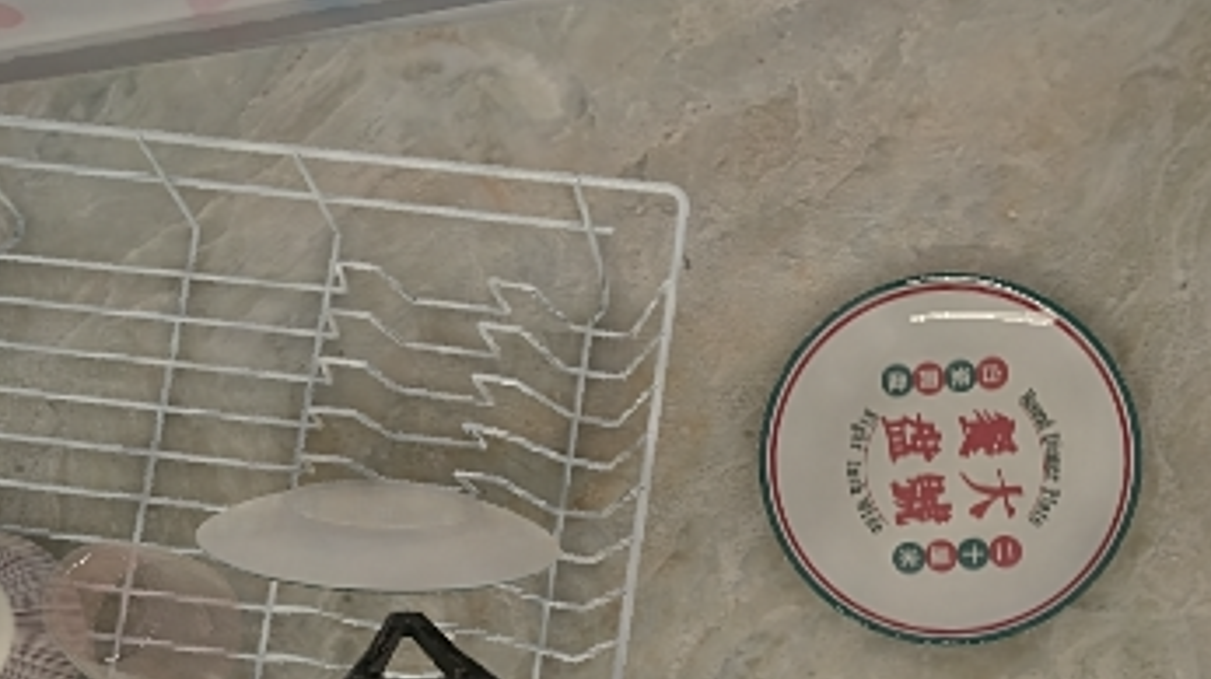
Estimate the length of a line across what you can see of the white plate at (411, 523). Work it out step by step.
True size: about 17.4 cm
Edges: (196, 537), (553, 537)
Size in pixels = 553 - 196 = 357 px
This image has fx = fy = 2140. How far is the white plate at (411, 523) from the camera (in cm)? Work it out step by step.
Distance = focal length * true size / size in pixels = 2140 * 17.4 / 357 = 104.3 cm
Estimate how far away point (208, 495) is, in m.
1.172
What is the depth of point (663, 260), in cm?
116.5
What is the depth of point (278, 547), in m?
1.007
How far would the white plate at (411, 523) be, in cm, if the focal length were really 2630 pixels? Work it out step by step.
Distance = focal length * true size / size in pixels = 2630 * 17.4 / 357 = 128.2 cm
